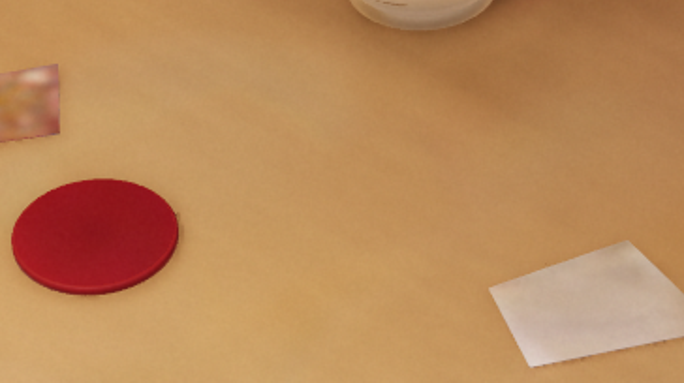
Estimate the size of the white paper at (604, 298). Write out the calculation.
Physical span ≈ 9.1 cm
Edge pixels: (505, 319), (674, 284)
Span in pixels = √((674 − 505)² + (319 − 284)²) = 173 px
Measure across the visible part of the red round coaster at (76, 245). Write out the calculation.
Physical span ≈ 9.0 cm
Edge pixels: (11, 237), (178, 237)
Span in pixels = 178 − 11 = 167 px
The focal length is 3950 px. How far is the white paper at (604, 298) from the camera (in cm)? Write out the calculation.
Depth = focal length × physical span ÷ span in pixels = 3950 × 9.1 ÷ 173 = 207.8 cm
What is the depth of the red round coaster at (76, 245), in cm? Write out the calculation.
Depth = focal length × physical span ÷ span in pixels = 3950 × 9.0 ÷ 167 = 212.9 cm
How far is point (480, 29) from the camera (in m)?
2.242
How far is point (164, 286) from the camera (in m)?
2.084
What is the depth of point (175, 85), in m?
2.219
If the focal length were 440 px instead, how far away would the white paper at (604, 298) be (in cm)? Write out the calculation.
Depth = focal length × physical span ÷ span in pixels = 440 × 9.1 ÷ 173 = 23.1 cm
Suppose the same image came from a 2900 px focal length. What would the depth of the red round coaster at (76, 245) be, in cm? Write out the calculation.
Depth = focal length × physical span ÷ span in pixels = 2900 × 9.0 ÷ 167 = 156.3 cm
